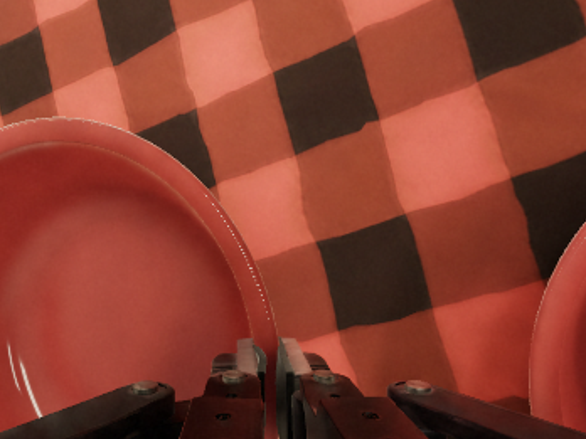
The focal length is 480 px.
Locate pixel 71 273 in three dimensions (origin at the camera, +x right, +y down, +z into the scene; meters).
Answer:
(-0.100, 0.024, 0.206)

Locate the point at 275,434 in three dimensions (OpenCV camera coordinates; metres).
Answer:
(-0.006, 0.059, 0.135)

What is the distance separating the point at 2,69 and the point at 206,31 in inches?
5.17

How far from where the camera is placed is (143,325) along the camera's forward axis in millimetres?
198

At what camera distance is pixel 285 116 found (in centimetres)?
22.2

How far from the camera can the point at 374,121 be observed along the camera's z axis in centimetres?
21.2

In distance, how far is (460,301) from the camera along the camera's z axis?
0.674 ft

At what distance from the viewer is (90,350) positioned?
20.4 cm

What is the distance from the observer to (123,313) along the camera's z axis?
0.200 m

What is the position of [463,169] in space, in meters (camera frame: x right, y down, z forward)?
(0.067, -0.021, 0.205)

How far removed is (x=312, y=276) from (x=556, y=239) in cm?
9.6

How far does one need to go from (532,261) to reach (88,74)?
0.228 metres

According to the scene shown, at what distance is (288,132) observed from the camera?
0.222 metres

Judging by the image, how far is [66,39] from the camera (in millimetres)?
250

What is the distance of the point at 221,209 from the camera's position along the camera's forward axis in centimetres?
13.8

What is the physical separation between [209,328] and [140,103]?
0.404 ft

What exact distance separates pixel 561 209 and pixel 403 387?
127 mm
